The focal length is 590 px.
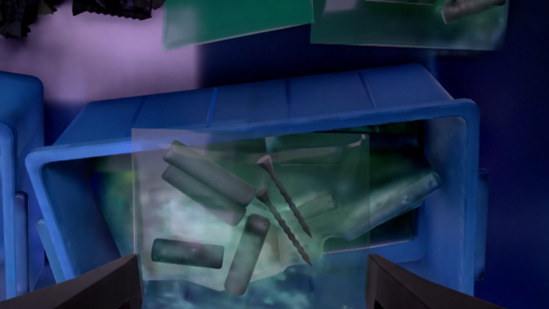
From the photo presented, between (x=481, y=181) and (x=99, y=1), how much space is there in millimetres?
140

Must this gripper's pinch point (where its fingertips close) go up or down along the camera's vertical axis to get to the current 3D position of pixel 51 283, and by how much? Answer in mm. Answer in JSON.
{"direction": "down", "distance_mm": 24}

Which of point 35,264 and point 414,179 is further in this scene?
point 35,264

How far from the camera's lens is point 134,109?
0.213m

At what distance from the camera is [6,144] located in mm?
182

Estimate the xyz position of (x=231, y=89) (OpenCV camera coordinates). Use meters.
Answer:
(-0.016, -0.024, 0.218)

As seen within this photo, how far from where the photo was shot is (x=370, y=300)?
0.525ft

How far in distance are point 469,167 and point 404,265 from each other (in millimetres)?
81

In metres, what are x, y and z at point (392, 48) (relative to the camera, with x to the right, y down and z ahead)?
(0.043, -0.039, 0.217)

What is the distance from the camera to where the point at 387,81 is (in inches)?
8.14

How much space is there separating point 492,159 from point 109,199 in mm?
151

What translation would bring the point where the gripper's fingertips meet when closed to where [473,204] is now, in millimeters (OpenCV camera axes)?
(71, -18, 25)

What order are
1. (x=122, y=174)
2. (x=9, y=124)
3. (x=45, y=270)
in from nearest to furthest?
(x=9, y=124) → (x=122, y=174) → (x=45, y=270)

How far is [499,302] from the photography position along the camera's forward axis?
0.271 metres

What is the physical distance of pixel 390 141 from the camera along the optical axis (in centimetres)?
21.0

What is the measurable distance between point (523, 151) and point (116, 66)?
163mm

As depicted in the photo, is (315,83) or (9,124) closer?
(9,124)

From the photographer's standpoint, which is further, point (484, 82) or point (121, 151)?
point (484, 82)

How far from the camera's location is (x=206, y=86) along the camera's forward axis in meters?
0.223

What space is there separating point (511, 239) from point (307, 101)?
12.0 centimetres

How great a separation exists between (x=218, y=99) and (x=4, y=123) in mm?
70

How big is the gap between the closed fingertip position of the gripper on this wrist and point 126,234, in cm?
7.6

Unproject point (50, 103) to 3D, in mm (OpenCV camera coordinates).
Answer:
(-86, -20, 226)

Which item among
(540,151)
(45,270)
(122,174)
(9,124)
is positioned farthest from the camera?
(45,270)

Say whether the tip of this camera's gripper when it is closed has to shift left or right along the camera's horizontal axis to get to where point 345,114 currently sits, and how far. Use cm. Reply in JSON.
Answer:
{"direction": "right", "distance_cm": 2.8}

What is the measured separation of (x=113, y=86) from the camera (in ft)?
0.731

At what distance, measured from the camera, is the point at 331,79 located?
0.215 meters
